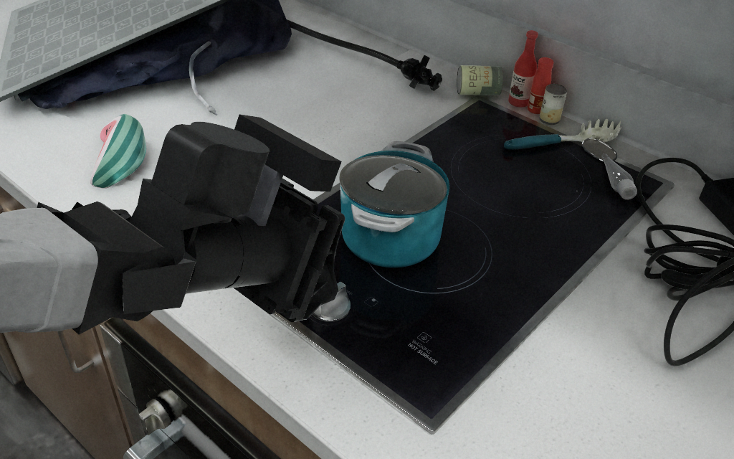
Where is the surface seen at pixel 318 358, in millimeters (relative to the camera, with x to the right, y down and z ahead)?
(-46, 122, 687)

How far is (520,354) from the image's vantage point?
69.8 centimetres

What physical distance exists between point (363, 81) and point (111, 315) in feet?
2.32

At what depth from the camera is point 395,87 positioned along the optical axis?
3.527ft

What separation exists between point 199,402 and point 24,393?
1.09 meters

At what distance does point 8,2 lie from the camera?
1.25 meters

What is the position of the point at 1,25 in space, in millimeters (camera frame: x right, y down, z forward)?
(-594, -332, 1182)

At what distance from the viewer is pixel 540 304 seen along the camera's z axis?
743mm

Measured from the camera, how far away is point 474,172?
91.2 cm

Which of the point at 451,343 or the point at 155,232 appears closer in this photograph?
the point at 155,232

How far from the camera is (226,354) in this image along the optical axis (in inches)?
27.01

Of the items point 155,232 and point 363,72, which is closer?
point 155,232

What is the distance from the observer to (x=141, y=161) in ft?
2.90

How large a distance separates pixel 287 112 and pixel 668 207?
0.51 m

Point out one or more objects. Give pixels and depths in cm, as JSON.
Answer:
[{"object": "grey pot lid", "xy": [378, 185], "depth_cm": 73.0}, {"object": "teal handled utensil", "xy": [522, 143], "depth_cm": 94.7}, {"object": "red bottle", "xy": [522, 90], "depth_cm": 102.3}, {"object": "green yellow container", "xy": [492, 83], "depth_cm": 103.8}, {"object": "teal pot", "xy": [386, 239], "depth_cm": 73.7}, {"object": "navy blue cloth", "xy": [177, 59], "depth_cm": 101.6}]

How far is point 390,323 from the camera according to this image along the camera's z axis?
28.22 inches

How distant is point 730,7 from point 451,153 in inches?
14.25

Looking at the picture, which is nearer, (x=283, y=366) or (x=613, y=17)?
(x=283, y=366)
